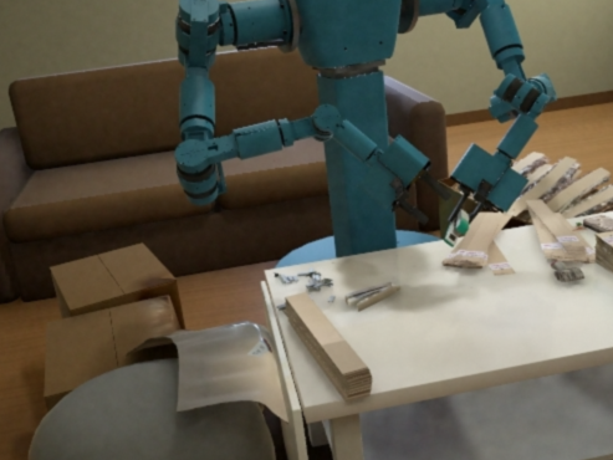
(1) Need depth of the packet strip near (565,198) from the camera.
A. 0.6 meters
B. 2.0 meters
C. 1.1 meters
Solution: B.
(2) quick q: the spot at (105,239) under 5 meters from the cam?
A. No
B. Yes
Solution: B.
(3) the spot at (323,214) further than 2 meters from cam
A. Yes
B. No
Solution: A.
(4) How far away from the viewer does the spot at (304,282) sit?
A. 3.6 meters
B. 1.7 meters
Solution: B.
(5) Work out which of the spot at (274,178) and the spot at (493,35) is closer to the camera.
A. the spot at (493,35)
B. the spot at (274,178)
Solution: A.
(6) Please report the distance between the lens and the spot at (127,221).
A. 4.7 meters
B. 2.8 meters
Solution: B.
